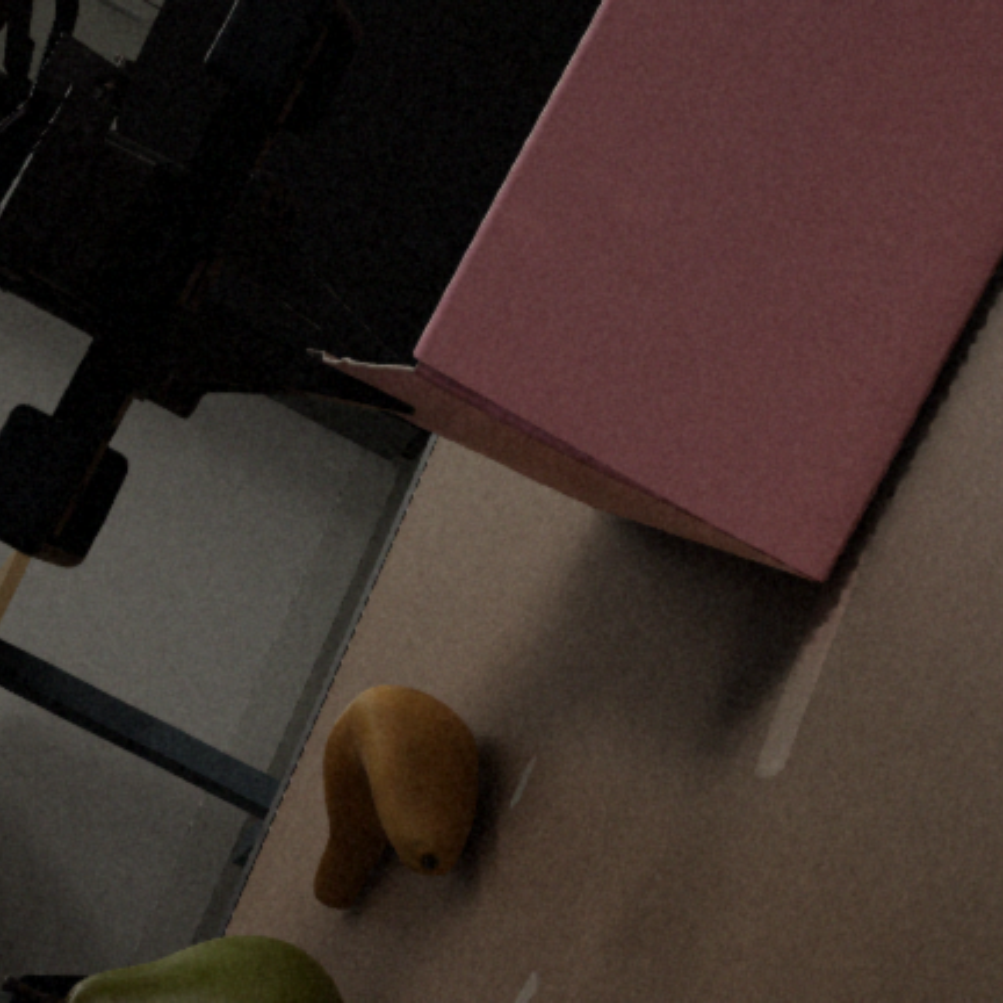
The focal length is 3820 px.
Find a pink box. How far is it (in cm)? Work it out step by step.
Pixel: (776, 175)
Edge pixels: (554, 90), (970, 317)
Span in pixels = sqrt((970 - 554)**2 + (317 - 90)**2) = 474 px
Actual span ~ 11.7 cm
Depth = focal length * actual span / span in pixels = 3820 * 11.7 / 474 = 94.3 cm
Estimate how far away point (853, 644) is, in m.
0.909
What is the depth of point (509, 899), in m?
1.105
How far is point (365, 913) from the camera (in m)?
1.286
